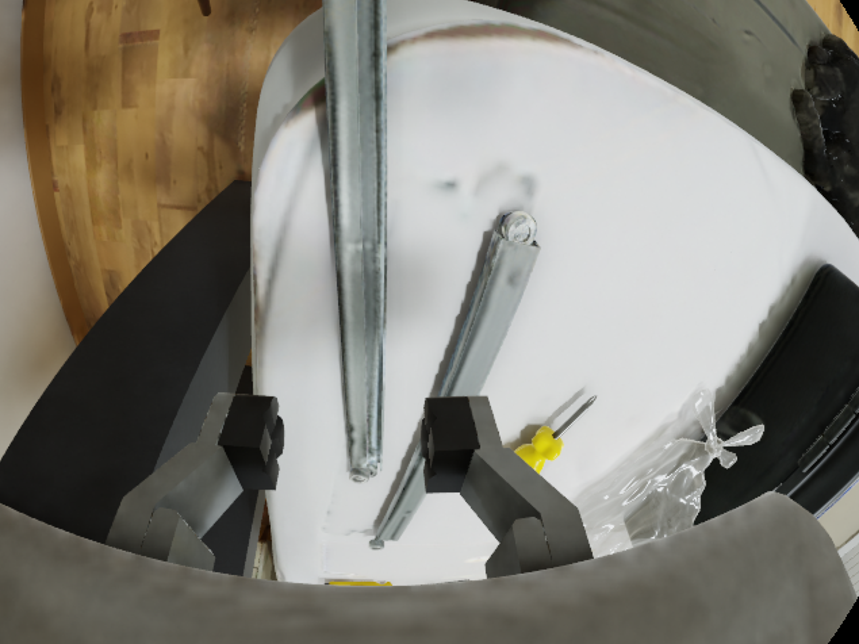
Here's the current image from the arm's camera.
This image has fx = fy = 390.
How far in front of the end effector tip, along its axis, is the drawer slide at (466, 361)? 7.2 cm.
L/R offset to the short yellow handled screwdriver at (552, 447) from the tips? 11.5 cm right.
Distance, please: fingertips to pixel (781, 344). 34.2 cm.
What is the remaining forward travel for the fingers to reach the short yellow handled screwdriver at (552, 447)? 6.5 cm.
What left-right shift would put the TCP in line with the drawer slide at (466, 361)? 5.0 cm right.
